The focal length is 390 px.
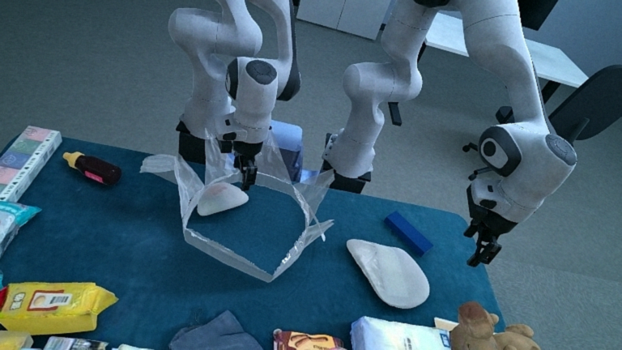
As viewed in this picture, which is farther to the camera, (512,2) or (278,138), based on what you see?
(278,138)

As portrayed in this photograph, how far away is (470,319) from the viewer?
0.872 metres

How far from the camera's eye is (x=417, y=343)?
872mm

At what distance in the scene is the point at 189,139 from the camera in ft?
4.212

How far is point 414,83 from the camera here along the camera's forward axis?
1138 mm

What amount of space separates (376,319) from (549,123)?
0.577 m

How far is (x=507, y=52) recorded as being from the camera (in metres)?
0.792

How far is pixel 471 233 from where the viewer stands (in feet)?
3.215

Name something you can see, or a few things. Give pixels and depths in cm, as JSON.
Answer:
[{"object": "blue block", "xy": [409, 235], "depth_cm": 117.3}, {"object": "yellow snack bag", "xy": [66, 298], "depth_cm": 73.1}, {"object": "translucent plastic bag", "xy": [167, 164], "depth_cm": 92.2}, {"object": "multicoloured long box", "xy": [33, 155], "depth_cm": 100.0}, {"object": "dark brown bottle", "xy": [95, 165], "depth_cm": 101.6}]

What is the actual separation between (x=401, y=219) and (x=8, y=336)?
98.2 cm

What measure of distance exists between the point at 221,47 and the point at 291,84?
275 millimetres

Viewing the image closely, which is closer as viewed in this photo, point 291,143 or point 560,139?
point 560,139

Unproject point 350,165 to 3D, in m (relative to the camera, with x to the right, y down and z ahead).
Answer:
(0.131, -0.031, 1.305)

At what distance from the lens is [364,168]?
1.336 metres

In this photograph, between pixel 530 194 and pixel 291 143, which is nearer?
pixel 530 194

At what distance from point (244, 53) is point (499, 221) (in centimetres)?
78.8

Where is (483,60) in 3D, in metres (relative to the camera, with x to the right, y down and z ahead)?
(0.363, -0.241, 0.822)

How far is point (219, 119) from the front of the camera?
92.8 cm
